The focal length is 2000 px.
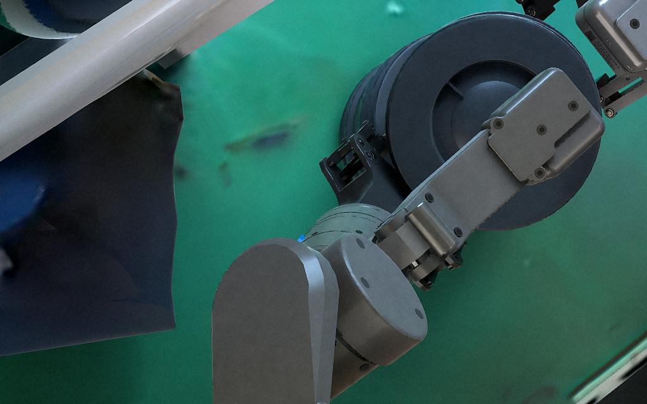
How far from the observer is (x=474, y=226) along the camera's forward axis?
94.1 centimetres

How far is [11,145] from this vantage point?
1.035m

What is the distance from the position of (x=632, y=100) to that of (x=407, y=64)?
0.502 feet

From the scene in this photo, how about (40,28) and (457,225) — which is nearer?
(457,225)

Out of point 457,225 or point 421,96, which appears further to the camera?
point 421,96

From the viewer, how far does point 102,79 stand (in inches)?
39.77

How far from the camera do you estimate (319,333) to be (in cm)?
81.3

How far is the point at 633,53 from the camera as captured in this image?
0.960m

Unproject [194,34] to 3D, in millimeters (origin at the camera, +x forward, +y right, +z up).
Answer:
(1141, -74, 96)

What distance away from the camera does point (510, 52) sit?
3.416 feet

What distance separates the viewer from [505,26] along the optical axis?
1.040 metres

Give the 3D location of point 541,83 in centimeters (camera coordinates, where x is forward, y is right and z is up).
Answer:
(95.4, 10.4, 5.6)

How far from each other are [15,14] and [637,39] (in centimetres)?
31.9

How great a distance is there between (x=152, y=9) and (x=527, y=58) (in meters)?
0.295

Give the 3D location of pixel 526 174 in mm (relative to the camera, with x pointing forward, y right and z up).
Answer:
(945, 96, 13)

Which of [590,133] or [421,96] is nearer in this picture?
[590,133]

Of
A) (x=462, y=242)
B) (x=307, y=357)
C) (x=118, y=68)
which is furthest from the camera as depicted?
(x=118, y=68)

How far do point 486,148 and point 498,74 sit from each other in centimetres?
11.2

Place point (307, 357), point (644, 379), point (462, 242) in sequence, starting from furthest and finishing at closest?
point (644, 379) > point (462, 242) > point (307, 357)

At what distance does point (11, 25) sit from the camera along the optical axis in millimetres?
1075

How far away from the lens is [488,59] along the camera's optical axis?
3.417 ft

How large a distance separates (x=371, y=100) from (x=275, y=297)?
0.355 meters

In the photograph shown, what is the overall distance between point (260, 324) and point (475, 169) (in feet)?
0.543
